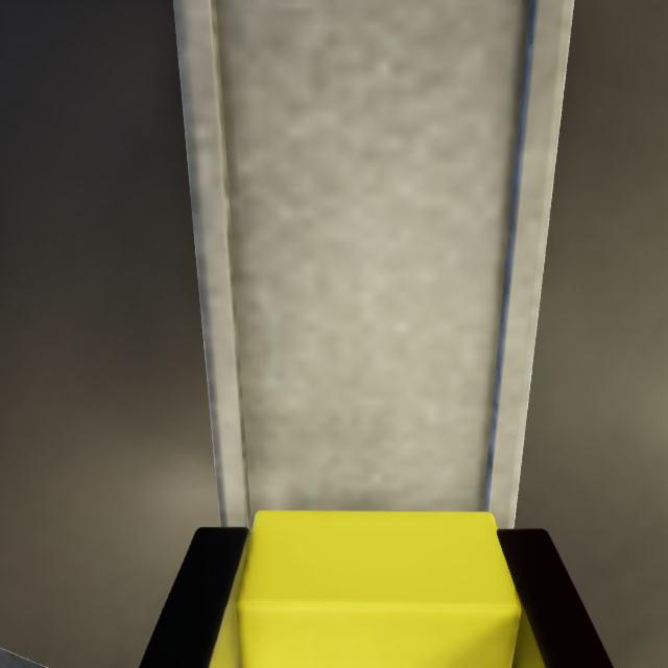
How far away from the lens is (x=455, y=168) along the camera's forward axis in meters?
0.083

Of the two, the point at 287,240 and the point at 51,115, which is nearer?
the point at 287,240

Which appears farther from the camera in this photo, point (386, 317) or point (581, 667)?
point (386, 317)

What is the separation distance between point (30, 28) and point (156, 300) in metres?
0.063

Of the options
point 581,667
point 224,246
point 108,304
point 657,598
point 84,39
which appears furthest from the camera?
point 657,598

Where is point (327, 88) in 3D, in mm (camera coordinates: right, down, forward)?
(-1, -32, 80)

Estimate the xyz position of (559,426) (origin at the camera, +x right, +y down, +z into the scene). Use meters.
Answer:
(0.060, 0.025, 0.162)

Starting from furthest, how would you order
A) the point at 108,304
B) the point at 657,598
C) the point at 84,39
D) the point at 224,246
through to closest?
the point at 657,598, the point at 108,304, the point at 84,39, the point at 224,246

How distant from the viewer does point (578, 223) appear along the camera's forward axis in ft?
0.467

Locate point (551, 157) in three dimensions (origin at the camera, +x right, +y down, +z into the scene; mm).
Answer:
(29, -23, 81)

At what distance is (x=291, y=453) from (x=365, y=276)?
32 mm

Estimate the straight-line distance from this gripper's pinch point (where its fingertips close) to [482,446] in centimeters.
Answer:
2.9

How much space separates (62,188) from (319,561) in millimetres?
107

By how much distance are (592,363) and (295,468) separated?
0.092m

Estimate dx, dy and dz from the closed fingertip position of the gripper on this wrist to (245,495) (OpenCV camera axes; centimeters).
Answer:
(-2.0, -0.8, 1.6)

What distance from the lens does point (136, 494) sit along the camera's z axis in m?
0.169

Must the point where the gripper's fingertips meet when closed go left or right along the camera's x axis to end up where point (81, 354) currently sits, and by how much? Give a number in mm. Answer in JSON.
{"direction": "left", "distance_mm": 69}

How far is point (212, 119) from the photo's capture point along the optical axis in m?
0.080

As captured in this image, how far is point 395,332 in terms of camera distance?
0.302 feet

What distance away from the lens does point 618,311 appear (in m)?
0.150

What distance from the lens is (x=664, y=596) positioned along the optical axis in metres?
0.183

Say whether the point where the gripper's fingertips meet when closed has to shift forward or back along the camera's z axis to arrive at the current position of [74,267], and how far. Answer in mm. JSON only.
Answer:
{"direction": "forward", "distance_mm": 61}

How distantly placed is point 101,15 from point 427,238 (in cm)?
9.0

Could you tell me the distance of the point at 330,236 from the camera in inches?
3.43

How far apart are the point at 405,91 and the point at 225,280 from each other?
36 millimetres

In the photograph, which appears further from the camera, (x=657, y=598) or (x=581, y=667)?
(x=657, y=598)

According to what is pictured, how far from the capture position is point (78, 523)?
0.567 feet
